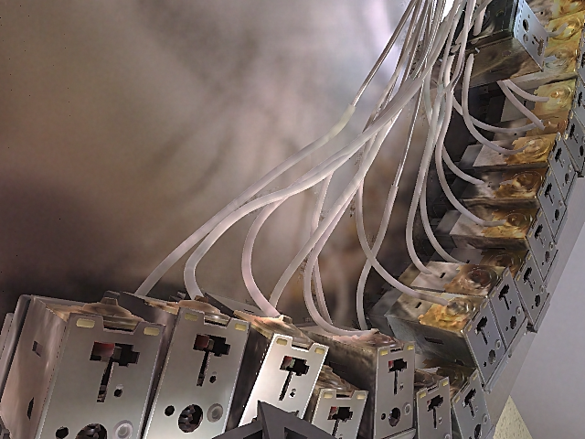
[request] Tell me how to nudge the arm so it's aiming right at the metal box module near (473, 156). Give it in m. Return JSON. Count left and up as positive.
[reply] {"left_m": -0.121, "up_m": 0.082}
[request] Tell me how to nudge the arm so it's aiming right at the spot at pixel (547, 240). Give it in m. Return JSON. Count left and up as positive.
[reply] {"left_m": -0.142, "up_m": 0.034}
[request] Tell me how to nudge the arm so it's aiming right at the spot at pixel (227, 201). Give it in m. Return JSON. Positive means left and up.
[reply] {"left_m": 0.022, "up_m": 0.055}
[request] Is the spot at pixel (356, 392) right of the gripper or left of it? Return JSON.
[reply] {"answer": "right"}
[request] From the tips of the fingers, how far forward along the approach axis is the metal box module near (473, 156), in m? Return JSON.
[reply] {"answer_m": 0.175}
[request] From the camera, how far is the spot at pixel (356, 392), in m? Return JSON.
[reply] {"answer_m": 0.146}
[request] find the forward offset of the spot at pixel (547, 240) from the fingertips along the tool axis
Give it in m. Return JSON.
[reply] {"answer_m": 0.129}
